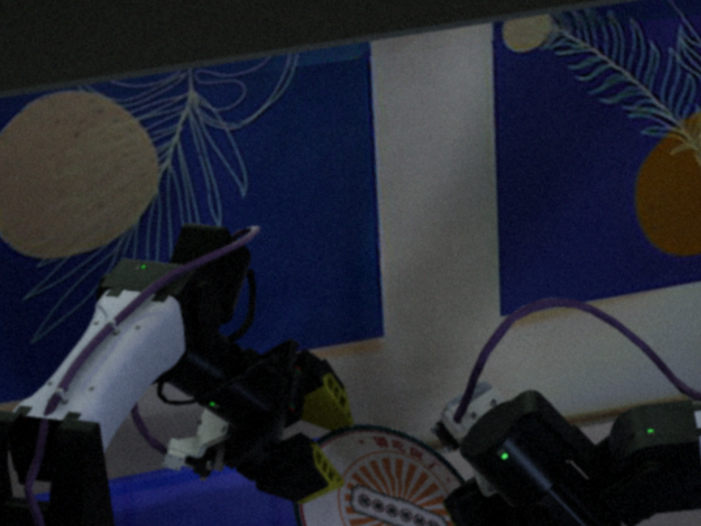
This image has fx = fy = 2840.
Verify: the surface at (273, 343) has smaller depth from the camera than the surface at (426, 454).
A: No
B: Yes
A: No
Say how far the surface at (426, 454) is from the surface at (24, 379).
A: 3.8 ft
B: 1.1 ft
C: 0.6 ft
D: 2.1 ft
D: 2.1 ft
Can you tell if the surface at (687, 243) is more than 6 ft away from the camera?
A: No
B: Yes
B: Yes
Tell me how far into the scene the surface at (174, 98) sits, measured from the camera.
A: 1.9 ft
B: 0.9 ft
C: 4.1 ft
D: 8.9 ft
D: 8.9 ft
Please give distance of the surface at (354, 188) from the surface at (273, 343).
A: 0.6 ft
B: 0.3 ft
A: 0.6 ft
